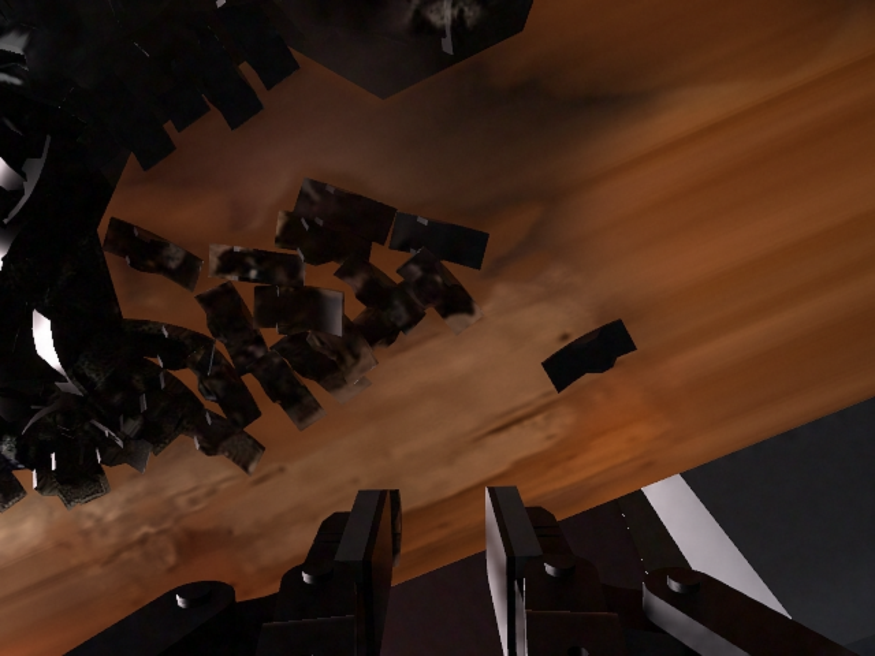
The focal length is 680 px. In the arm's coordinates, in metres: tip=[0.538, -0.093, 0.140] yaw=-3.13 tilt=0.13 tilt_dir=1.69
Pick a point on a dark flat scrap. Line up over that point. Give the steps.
Dark flat scrap: pixel (218, 435)
Spot straight below the gripper: (432, 397)
Error right in the picture ≈ -0.074 m
Error up in the picture ≈ -0.011 m
Picture right, in the arm's axes = (cos(yaw), sin(yaw)) = (cos(-3.13), sin(-3.13)) = (-1.000, -0.012)
Picture up, in the arm's axes = (-sin(yaw), cos(yaw)) = (0.012, -1.000)
Move = error right × picture right + error up × picture up = -0.074 × (-1.000, -0.012) + (-0.011) × (0.012, -1.000) = (0.074, 0.012) m
Target = tip + move = (0.538, -0.093) + (0.074, 0.012) = (0.612, -0.081) m
Length of the move = √(0.074² + 0.012²) = 0.075 m
Already lined up (within 0.02 m)? 0.075 ≥ 0.02, so no
